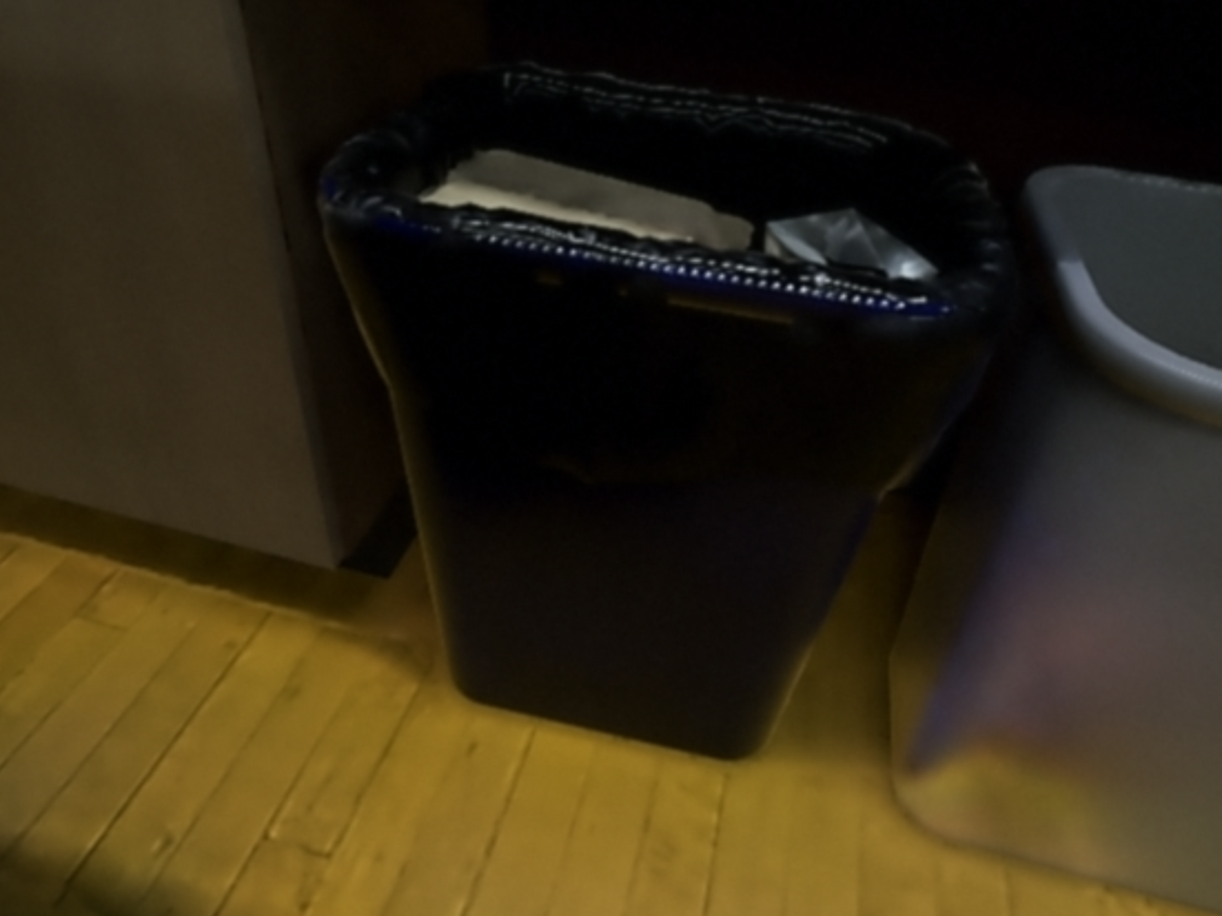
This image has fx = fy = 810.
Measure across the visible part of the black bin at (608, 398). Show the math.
Actual span ≈ 54.1 cm
Opposite edges: (595, 731), (690, 91)
Apparent span = √((690 − 595)² + (731 − 91)²) = 647 px
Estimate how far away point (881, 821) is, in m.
0.689
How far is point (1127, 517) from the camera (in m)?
0.431
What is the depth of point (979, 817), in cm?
64.1
